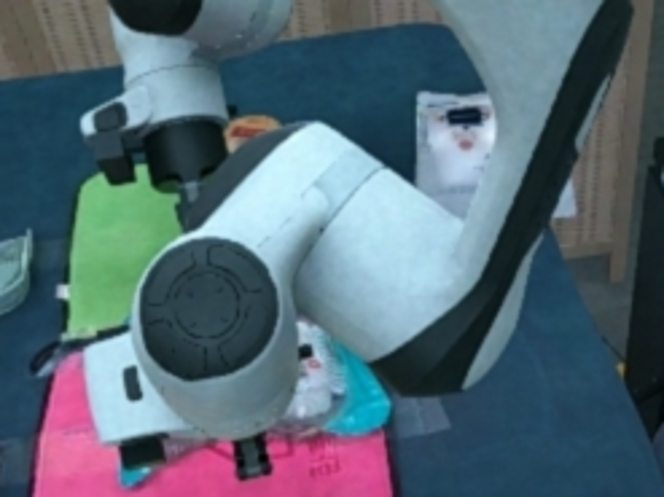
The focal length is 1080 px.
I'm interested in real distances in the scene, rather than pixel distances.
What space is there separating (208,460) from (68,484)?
116mm

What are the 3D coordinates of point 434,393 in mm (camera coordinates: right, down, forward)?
(56, 80, 588)

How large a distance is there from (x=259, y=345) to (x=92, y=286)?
0.610 meters

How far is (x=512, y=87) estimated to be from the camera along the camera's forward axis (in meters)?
0.477

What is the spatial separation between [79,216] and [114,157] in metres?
0.250

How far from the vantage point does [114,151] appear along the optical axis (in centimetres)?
96.6

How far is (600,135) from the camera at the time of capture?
1925mm

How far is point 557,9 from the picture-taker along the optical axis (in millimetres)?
452

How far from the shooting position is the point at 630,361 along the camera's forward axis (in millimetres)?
1333

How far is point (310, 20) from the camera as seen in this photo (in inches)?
69.01

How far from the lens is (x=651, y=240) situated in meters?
1.185

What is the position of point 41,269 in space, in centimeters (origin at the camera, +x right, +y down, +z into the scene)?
(-29.8, 2.3, 113.4)

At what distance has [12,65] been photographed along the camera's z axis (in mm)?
1831

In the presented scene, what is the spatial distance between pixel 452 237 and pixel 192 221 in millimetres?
141

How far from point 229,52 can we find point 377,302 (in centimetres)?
50.2

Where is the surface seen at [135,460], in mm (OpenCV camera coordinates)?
(-123, 133, 677)

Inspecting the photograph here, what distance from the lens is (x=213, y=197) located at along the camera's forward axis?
1.942 feet

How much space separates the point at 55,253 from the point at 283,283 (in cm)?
66.9
